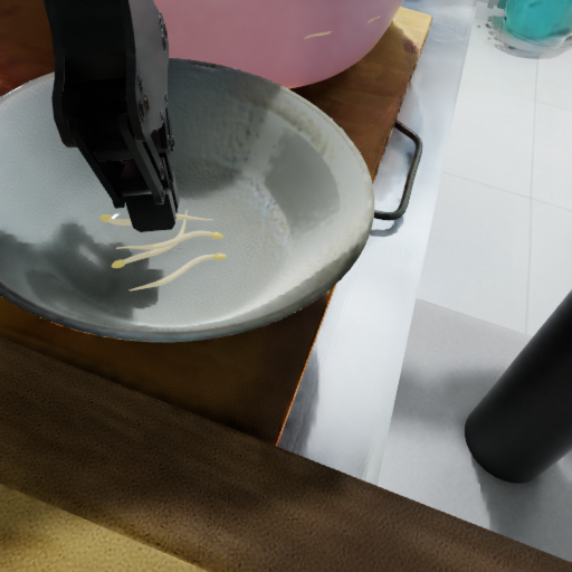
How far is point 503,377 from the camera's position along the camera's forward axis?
0.758m

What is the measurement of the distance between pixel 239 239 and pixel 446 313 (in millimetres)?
797

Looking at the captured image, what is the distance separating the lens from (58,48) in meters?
0.168

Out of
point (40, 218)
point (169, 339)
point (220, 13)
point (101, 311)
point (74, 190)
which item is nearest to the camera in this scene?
point (169, 339)

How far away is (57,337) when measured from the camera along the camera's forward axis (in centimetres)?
23.8

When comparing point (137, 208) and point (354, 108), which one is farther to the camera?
point (354, 108)

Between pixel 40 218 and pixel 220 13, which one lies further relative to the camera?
pixel 220 13

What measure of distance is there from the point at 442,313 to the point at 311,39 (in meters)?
0.751

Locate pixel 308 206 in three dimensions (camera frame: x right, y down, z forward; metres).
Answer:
(0.011, -0.038, 0.262)

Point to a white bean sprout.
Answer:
[160,283]

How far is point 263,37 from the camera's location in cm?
31.7

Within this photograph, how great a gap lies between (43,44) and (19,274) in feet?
0.849

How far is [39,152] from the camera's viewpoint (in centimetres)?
25.1

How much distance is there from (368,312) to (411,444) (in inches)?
23.62

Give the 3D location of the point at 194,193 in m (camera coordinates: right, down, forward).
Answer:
(-0.048, -0.048, 0.289)

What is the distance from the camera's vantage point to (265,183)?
0.283 metres

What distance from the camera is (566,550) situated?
758 mm

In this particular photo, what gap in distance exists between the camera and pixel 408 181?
1.158 feet
